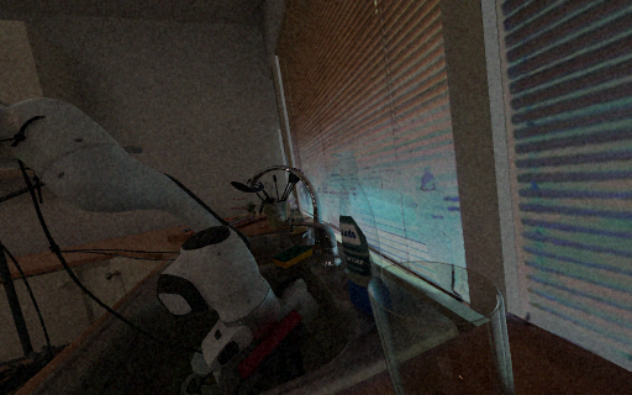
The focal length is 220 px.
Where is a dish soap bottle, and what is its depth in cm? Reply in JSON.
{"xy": [363, 268], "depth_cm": 33.4}
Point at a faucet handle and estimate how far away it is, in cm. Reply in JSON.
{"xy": [326, 241], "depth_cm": 53.5}
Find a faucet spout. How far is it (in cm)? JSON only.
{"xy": [306, 180], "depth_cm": 64.3}
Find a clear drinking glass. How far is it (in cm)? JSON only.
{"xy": [424, 335], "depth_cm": 10.8}
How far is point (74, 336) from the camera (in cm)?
108.3
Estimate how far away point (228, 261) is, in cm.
31.7
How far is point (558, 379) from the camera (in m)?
0.210
